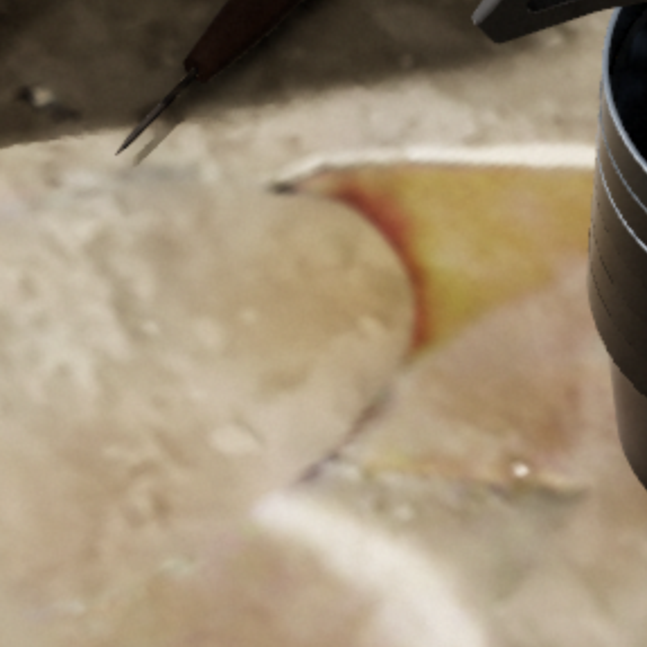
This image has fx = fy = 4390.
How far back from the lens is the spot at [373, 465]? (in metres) around 1.56 m
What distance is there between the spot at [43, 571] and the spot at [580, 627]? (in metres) around 0.19 m
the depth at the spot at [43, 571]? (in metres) around 1.52 m
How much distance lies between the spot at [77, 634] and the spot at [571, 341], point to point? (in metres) around 0.22 m
